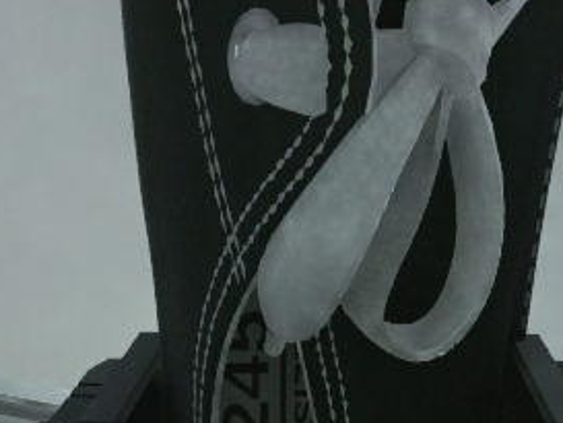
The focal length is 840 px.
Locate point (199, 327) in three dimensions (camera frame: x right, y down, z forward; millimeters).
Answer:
(-10, 15, 108)

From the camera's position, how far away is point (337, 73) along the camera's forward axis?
0.262 ft

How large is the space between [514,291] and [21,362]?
0.289 m

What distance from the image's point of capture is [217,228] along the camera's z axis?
10.0cm

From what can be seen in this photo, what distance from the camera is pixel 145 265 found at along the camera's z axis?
1.200ft

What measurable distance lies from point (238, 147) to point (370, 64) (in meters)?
0.022

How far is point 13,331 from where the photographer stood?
377 mm

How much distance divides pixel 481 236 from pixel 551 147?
0.154 ft

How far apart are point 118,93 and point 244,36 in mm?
269

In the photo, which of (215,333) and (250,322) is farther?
(250,322)

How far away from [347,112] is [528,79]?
6.0 cm

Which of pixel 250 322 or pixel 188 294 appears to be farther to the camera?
pixel 250 322

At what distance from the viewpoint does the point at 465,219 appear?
0.098 m

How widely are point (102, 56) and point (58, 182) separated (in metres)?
0.056

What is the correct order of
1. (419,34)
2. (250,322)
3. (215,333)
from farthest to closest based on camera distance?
(250,322)
(215,333)
(419,34)

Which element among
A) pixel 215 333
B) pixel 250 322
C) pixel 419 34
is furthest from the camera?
pixel 250 322

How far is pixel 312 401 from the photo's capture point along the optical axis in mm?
118

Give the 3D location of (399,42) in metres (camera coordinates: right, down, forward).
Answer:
(0.011, -0.016, 0.081)

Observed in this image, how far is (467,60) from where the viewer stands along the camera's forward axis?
8.0 cm

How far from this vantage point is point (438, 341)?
0.348ft

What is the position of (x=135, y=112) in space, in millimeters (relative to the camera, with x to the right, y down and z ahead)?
(-21, -14, 122)

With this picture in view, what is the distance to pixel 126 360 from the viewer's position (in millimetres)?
138

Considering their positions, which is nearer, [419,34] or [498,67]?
[419,34]
